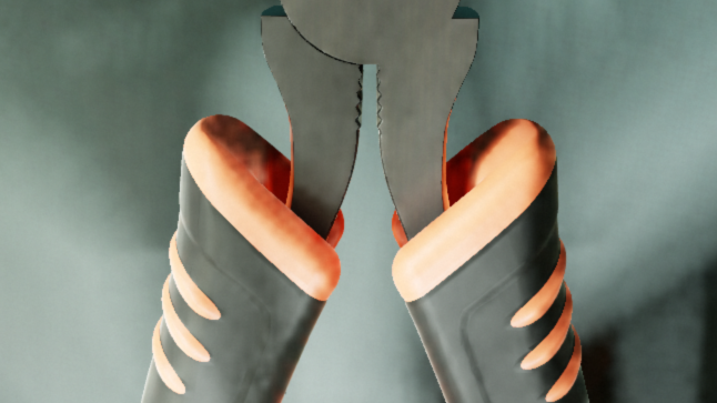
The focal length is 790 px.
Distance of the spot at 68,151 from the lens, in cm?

11.5 centimetres.

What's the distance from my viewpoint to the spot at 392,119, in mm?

69 millimetres.

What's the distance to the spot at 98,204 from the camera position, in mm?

118 millimetres.

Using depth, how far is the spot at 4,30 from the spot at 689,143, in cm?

9.8 centimetres.

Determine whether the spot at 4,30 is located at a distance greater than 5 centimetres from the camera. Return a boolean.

True

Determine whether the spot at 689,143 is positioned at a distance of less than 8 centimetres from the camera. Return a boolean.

False

